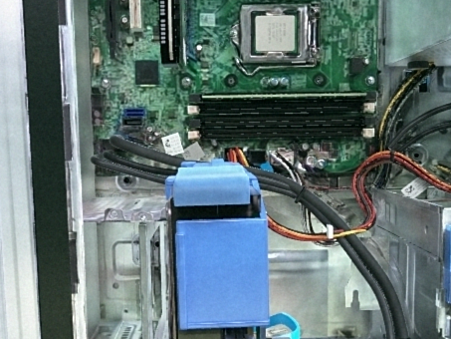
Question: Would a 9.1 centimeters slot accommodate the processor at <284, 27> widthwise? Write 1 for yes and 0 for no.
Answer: 1

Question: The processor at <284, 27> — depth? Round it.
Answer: 47 centimeters

